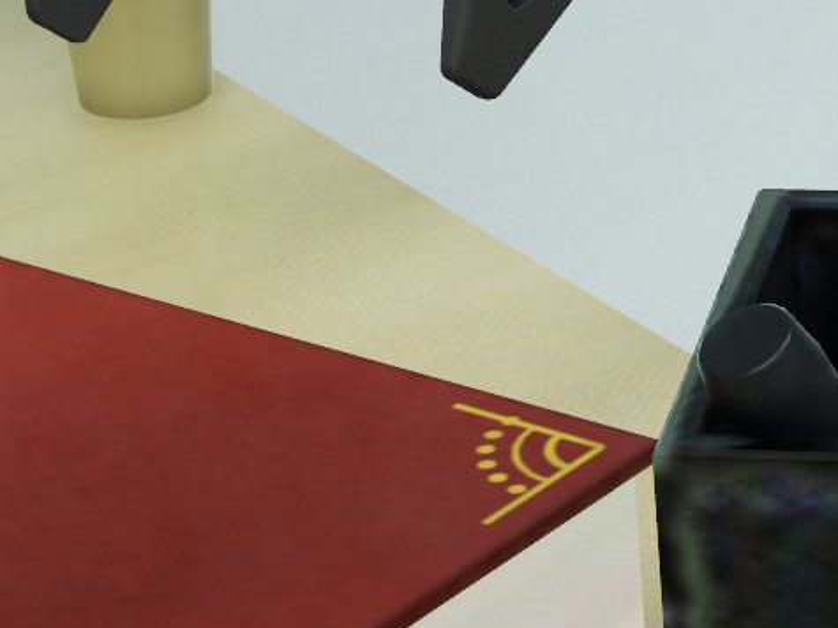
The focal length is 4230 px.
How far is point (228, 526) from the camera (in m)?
0.68
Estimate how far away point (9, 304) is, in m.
0.77
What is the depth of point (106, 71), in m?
0.98
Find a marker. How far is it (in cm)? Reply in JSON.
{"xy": [741, 373], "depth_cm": 54.8}
